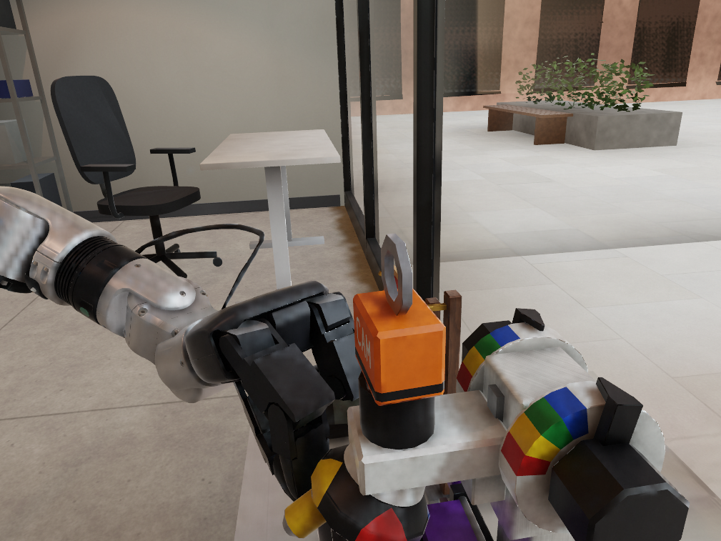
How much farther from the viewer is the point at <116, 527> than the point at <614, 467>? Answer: 116cm
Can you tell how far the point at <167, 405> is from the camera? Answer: 183cm
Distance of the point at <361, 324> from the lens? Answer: 21cm
